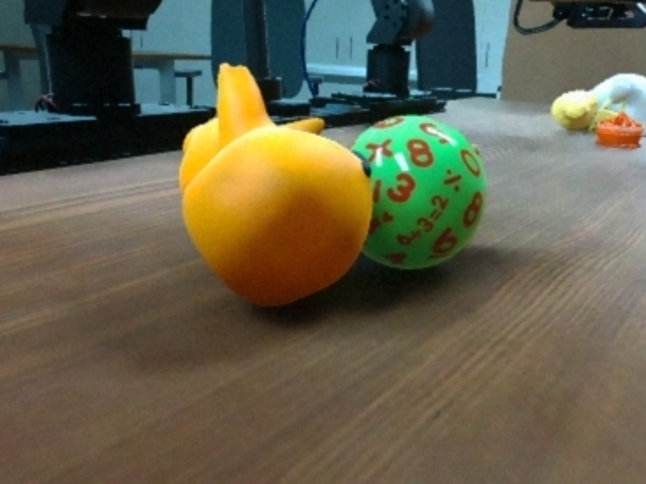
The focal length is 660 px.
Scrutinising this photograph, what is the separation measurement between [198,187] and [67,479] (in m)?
0.109

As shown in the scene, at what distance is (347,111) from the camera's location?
2.701ft

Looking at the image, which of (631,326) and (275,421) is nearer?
(275,421)

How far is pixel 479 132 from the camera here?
812mm

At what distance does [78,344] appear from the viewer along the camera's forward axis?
0.699 ft

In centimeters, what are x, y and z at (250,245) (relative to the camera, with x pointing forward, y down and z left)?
(21.5, 0.1, 2.3)

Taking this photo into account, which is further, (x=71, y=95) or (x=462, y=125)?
(x=462, y=125)

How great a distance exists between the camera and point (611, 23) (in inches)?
28.78

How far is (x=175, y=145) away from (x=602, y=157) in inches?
16.24

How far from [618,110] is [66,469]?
0.828 metres

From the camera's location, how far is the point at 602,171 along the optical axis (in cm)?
56.7

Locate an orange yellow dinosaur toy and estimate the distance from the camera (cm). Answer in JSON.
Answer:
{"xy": [291, 240], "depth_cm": 21.6}

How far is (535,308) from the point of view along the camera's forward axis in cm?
25.0

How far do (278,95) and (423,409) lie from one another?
2.018 feet

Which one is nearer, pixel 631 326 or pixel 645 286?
pixel 631 326

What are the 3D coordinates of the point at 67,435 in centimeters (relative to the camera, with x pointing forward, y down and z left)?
(16.3, 4.8, 6.2)

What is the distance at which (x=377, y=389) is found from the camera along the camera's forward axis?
7.36 inches

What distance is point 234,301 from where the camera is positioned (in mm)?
251
